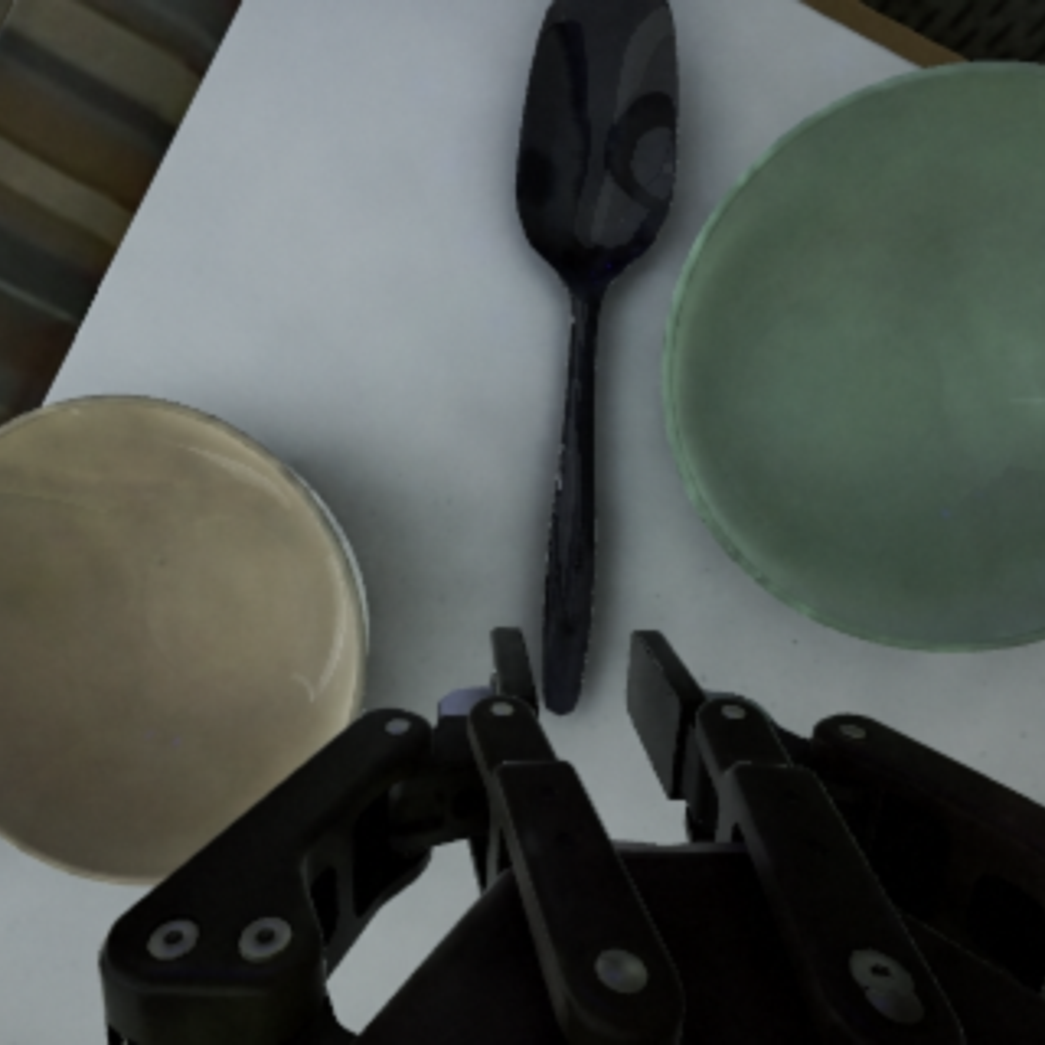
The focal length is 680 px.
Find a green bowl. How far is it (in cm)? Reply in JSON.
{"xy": [1010, 442], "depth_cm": 22.6}
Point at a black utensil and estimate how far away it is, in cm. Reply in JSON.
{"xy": [612, 83], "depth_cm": 22.8}
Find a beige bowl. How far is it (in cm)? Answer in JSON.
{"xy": [125, 631], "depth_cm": 27.2}
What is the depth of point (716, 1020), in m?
0.068
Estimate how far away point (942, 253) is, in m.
0.224
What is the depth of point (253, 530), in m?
0.268
